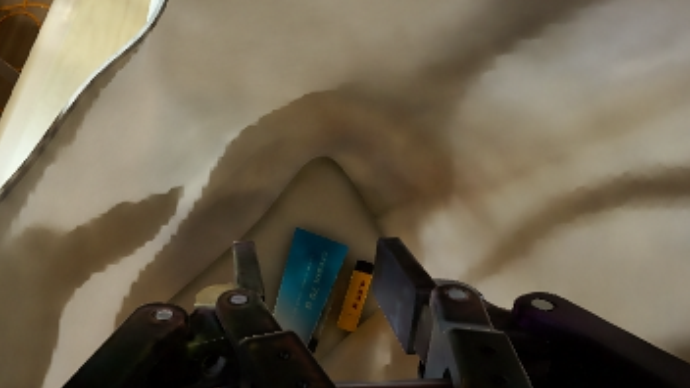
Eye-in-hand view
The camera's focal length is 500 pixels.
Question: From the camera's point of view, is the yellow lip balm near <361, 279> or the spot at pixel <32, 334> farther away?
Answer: The yellow lip balm near <361, 279>

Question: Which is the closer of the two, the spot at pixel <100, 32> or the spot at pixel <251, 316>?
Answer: The spot at pixel <251, 316>

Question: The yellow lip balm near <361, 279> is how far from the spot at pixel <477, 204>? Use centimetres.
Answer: 16.9 centimetres

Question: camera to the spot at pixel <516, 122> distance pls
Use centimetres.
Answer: 20.2 centimetres

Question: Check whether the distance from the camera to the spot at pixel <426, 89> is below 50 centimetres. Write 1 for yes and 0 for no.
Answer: 1

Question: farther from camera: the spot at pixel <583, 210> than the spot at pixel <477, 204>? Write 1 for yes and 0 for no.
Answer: 0

